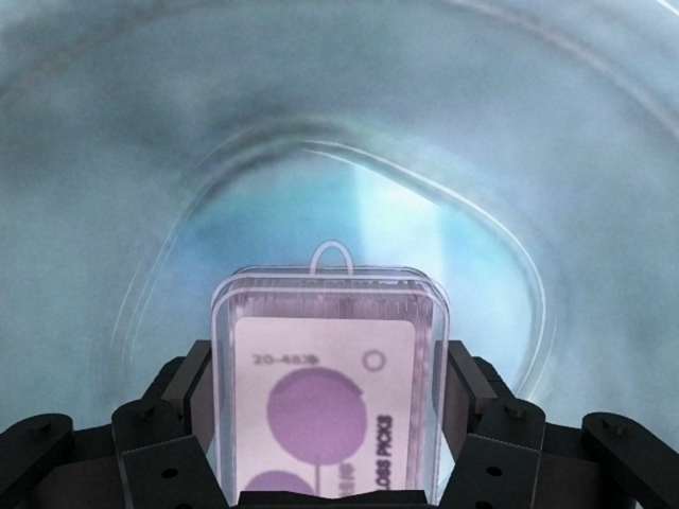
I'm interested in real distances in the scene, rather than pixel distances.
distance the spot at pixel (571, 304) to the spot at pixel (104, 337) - 180 mm
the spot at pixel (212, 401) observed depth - 139 mm
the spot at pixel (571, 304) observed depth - 200 mm
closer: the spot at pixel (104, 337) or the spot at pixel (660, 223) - the spot at pixel (660, 223)
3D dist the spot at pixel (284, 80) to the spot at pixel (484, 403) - 111 mm
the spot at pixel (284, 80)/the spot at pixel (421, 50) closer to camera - the spot at pixel (421, 50)
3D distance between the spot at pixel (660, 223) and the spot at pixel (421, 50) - 81 mm
